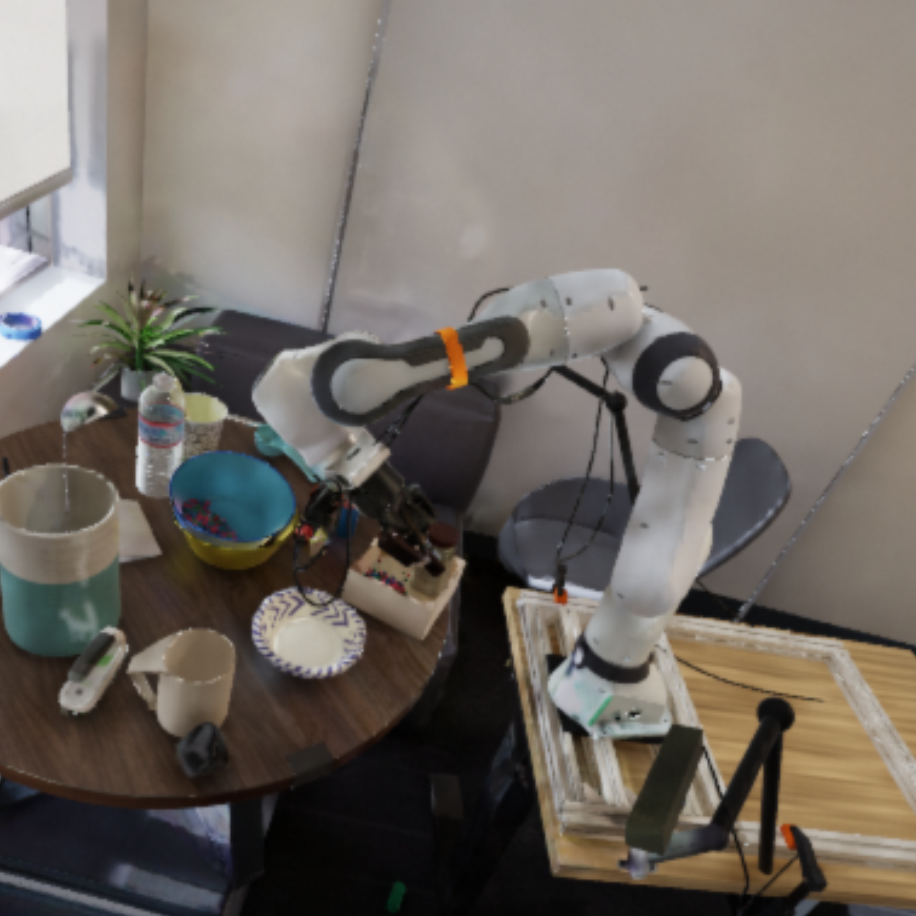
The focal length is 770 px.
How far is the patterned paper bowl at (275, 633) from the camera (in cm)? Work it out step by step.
Real span ~ 14.5 cm
Edge pixels: (254, 620), (363, 650)
Span in pixels = sqrt((363 - 254)**2 + (650 - 620)**2) = 113 px
Distance from the camera = focal length * real span / span in pixels = 770 * 14.5 / 113 = 98.8 cm
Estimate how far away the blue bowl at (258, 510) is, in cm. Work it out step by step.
Real span ~ 17.5 cm
Edge pixels: (170, 500), (295, 500)
Span in pixels = 295 - 170 = 125 px
Distance from the camera = focal length * real span / span in pixels = 770 * 17.5 / 125 = 107.8 cm
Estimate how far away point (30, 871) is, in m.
1.137
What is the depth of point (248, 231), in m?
2.269
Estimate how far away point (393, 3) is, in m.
1.899
